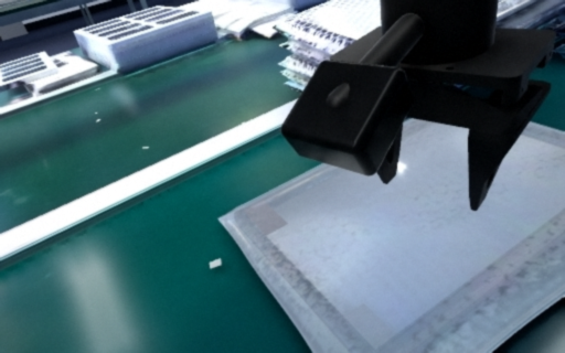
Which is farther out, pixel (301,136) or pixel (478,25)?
pixel (478,25)
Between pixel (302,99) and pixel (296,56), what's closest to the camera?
pixel (302,99)
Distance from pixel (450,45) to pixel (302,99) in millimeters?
80 millimeters
